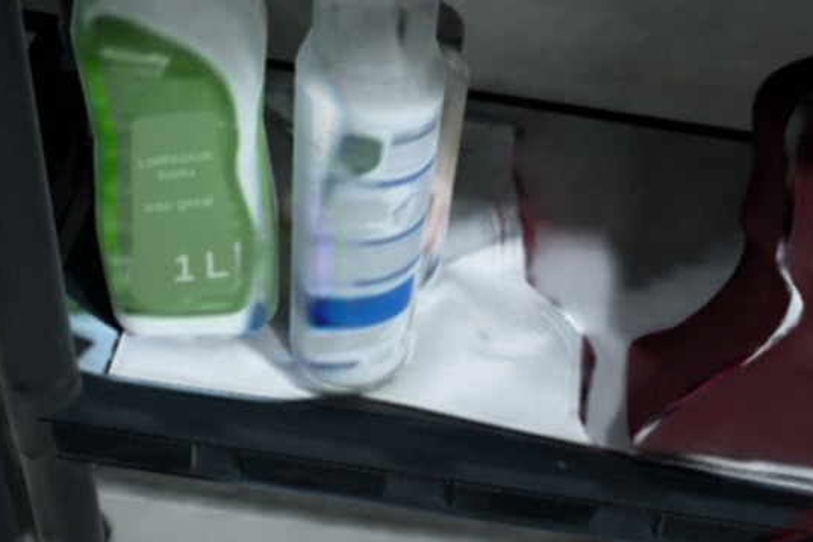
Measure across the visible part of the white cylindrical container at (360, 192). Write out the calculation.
Actual size ≈ 5.9 cm
Edge pixels: (292, 191), (431, 194)
Size in the image = √((431 - 292)² + (194 - 191)²) = 139 px
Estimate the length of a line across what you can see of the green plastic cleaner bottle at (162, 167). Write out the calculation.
Actual size ≈ 7.4 cm
Edge pixels: (95, 171), (270, 161)
Size in the image = √((270 - 95)² + (171 - 161)²) = 175 px
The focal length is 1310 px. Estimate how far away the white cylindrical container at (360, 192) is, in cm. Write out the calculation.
Distance from the camera = focal length × actual size / size in the image = 1310 × 5.9 / 139 = 55.6 cm
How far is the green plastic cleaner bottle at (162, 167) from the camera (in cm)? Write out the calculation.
Distance from the camera = focal length × actual size / size in the image = 1310 × 7.4 / 175 = 55.4 cm
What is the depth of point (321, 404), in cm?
63.0
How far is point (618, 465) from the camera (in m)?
0.633
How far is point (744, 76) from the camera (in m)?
0.802
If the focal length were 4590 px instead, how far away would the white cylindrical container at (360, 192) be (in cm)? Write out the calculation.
Distance from the camera = focal length × actual size / size in the image = 4590 × 5.9 / 139 = 194.8 cm
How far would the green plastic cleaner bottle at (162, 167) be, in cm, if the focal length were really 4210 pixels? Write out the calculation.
Distance from the camera = focal length × actual size / size in the image = 4210 × 7.4 / 175 = 178.0 cm
